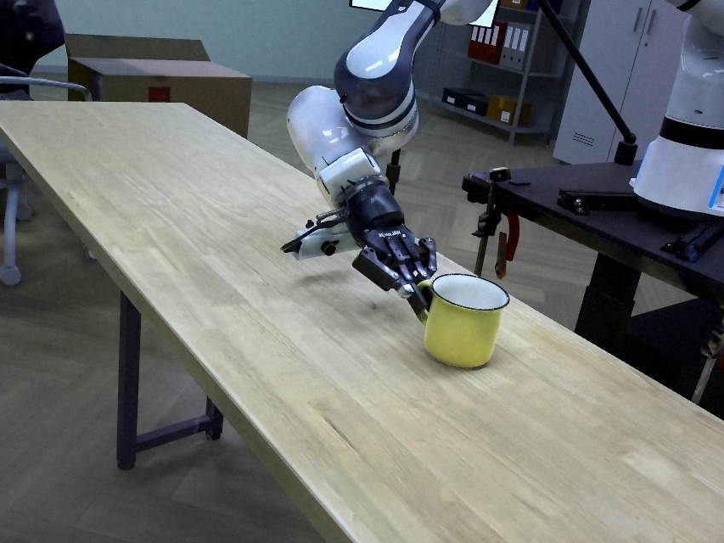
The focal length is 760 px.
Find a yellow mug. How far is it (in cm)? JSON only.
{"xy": [473, 321], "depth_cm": 88.4}
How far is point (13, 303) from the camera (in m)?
2.330
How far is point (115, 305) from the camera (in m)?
2.412
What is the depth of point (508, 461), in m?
0.754
